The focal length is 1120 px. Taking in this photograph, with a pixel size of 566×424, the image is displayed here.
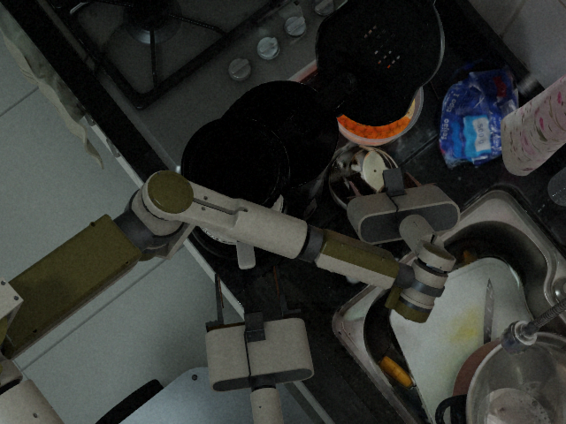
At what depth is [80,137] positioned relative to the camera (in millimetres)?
2274

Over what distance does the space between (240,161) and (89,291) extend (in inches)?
16.65

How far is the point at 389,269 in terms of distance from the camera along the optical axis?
4.854 ft

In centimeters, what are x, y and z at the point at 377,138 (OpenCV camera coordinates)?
(15.8, -12.4, 188.3)

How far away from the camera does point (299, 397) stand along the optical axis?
2.754 meters

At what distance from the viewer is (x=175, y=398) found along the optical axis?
2391mm

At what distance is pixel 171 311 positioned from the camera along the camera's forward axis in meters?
2.786

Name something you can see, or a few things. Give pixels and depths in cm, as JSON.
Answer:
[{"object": "blue plastic package", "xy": [470, 130], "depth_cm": 193.4}, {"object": "black round container", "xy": [214, 161], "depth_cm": 167.5}, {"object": "clear water bottle", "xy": [561, 188], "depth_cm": 186.8}]

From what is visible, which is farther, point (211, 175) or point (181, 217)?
point (211, 175)

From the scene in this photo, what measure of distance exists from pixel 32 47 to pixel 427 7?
84.6cm

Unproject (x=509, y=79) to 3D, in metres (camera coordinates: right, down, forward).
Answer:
(0.381, -0.222, 1.890)

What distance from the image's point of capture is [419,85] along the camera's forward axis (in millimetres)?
1508

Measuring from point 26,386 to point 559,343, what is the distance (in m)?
1.059

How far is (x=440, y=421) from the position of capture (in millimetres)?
1891

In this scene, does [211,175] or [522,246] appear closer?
[211,175]

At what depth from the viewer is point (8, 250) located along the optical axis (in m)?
2.805

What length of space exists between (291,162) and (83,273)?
517 millimetres

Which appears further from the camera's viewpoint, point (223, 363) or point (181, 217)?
point (223, 363)
